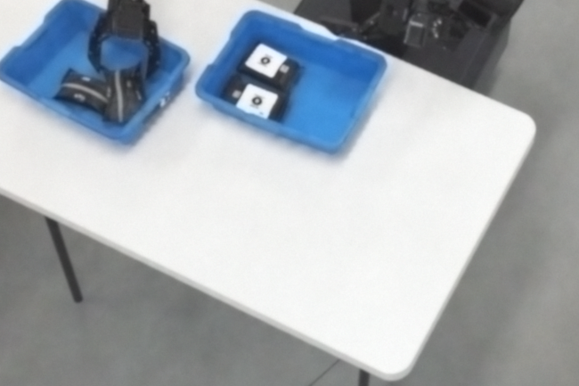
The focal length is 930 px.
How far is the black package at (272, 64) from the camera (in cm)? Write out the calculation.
Real size ≈ 7.0 cm
Endpoints: (261, 83), (279, 53)
Apparent size = √((279 - 261)² + (83 - 53)²) = 35 px
Depth = focal length · real size / apparent size = 930 · 7.0 / 35 = 186.0 cm
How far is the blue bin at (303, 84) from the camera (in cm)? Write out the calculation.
Real size ≈ 32.0 cm
Endpoints: (219, 52), (365, 108)
Apparent size = √((365 - 219)² + (108 - 52)²) = 156 px
Depth = focal length · real size / apparent size = 930 · 32.0 / 156 = 190.8 cm
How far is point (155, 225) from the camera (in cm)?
173.1
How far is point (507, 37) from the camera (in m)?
2.728
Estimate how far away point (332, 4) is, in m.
2.647
